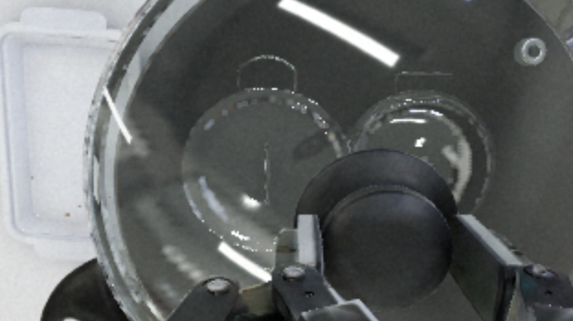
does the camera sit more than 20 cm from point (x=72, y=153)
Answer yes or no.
Yes.
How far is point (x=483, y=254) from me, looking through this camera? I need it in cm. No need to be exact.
Looks like 13 cm.
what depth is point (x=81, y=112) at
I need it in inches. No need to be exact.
13 in.
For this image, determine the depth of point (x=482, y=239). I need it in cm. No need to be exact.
About 14 cm.
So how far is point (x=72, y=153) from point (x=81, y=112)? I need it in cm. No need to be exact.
It comes to 3 cm.
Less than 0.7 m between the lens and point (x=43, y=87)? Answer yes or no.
Yes.
